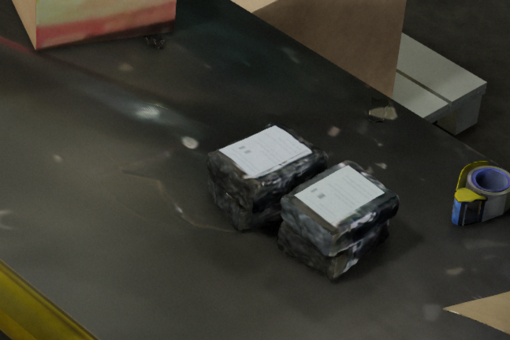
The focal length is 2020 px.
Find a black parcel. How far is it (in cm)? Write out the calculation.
Pixel: (344, 191)
Edges: (318, 174), (362, 240)
Size in the image = √((362 - 318)² + (240 - 174)²) = 79 px
Real size ≈ 15.1 cm
Distance from the camera = focal length × real size / size in the image = 2020 × 15.1 / 79 = 386.1 cm
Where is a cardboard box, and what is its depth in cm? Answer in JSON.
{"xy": [488, 311], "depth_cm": 336.5}
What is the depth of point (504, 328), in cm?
329.6
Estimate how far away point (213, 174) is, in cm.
370.8
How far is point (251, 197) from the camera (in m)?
3.641
